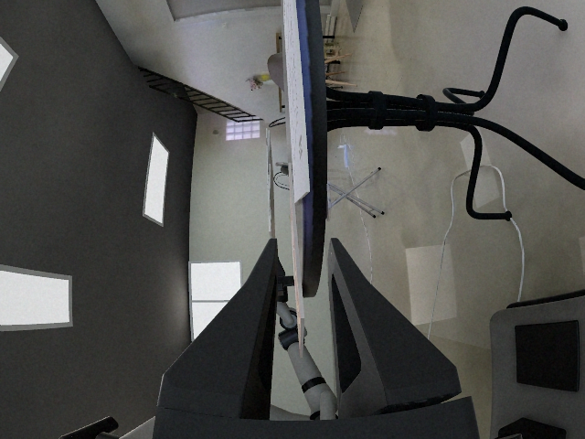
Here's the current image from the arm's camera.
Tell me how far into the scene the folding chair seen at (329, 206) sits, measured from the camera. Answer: 197.2cm
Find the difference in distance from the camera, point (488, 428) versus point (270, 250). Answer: 58.2cm
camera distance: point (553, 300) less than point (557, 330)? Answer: no
